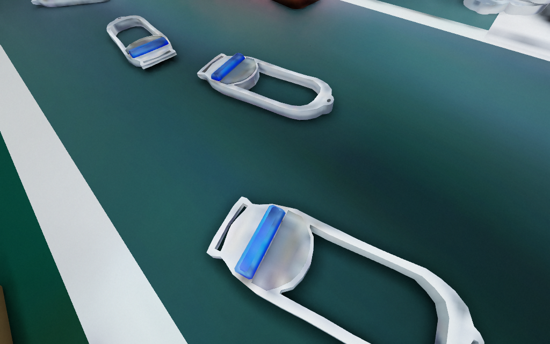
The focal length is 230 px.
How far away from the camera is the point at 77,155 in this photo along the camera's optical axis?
0.710 feet

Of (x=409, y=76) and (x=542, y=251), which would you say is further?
(x=409, y=76)

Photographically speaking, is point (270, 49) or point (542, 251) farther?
point (270, 49)

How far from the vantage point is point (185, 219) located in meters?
0.174

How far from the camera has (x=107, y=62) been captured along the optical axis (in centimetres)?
30.5

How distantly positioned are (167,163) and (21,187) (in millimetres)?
124

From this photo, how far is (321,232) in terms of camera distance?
0.152 meters

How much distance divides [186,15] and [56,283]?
0.384 metres

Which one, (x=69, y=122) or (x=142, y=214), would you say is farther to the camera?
(x=69, y=122)

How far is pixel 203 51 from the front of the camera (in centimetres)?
30.5

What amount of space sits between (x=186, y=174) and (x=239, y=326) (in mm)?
120

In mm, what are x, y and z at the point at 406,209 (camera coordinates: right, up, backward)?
(94, -27, -167)

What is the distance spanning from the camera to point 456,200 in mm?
169

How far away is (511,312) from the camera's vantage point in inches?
5.12

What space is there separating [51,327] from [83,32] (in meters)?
0.408

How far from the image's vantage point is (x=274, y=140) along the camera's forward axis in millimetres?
212

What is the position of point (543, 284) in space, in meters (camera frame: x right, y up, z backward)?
(0.157, -0.066, -0.136)

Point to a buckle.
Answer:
(279,254)
